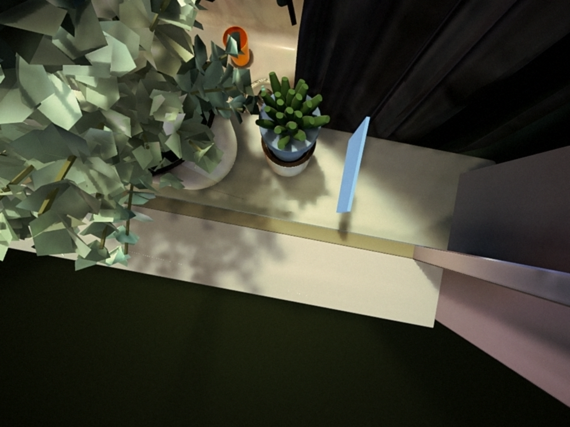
Between point (299, 127) and the potted plant at (128, 119), the one more in the foreground is the potted plant at (128, 119).
The nearer to the camera, of point (64, 102) and point (116, 257), is point (64, 102).
Point (291, 143) is farther from the camera than point (138, 129) by 58 millimetres.
The distance from the camera to point (129, 154) is 99 millimetres.
The direct distance between the potted plant at (128, 119) and point (64, 102) works out to 17 millimetres.
From the viewpoint of this photo, point (294, 100) is 128 millimetres away.
